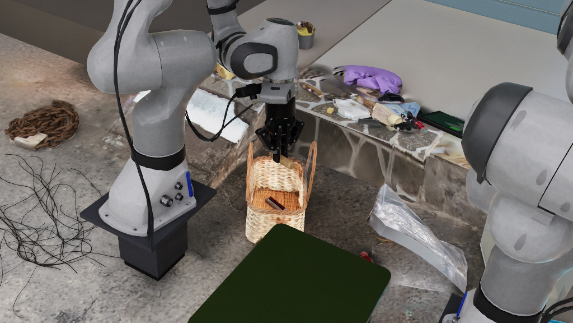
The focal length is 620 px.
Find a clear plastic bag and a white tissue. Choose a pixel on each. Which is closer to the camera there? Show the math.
Clear plastic bag: pixel (389, 218), depth ≈ 144.9 cm
White tissue: pixel (344, 107), depth ≈ 181.2 cm
Depths: 144.9 < 181.2
Answer: clear plastic bag
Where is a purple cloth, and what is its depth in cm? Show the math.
Pixel: (386, 80)
Opposite edges: (333, 69), (402, 85)
Apparent size = √((402 − 333)² + (85 − 69)²) = 71 px
Real size ≈ 21.8 cm
Distance from the camera = focal length × real size / apparent size = 620 × 21.8 / 71 = 190.4 cm
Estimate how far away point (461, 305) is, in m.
1.141
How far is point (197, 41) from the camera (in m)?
1.213
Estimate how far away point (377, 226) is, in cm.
143.7
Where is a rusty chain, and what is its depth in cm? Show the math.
Pixel: (38, 141)
Opposite edges: (9, 136), (78, 120)
Apparent size = √((78 − 9)² + (136 − 120)²) = 71 px
Real size ≈ 20.4 cm
Distance from the camera = focal length × real size / apparent size = 620 × 20.4 / 71 = 178.1 cm
